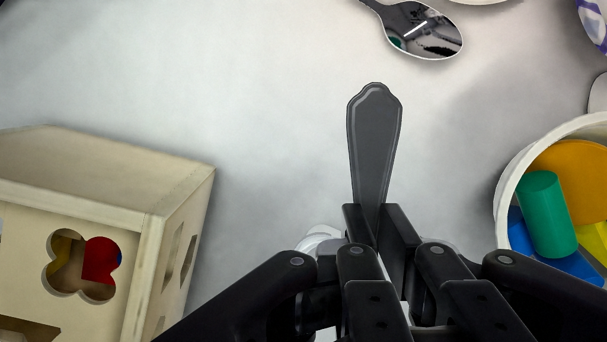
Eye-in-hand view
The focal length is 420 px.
Distance of the silver utensil at pixel (379, 104) from the lens?
[1] 16.4 centimetres [2] 28.3 centimetres
1

What's the distance from my viewpoint to the spot at (496, 189)?
[1] 70.0 centimetres [2] 33.6 centimetres [3] 16.1 centimetres [4] 7.8 centimetres
2

Which lies at the greater depth: the silver spoon at pixel (425, 26) or the spot at (225, 309)?
[1] the spot at (225, 309) [2] the silver spoon at pixel (425, 26)
2

What's the z-distance of the green block at pixel (538, 197) from the camera?
[1] 18.8 centimetres [2] 28.9 centimetres [3] 44.4 centimetres
2

depth from camera for the spot at (583, 146)
[1] 28.6 centimetres [2] 14.7 centimetres [3] 7.5 centimetres
1

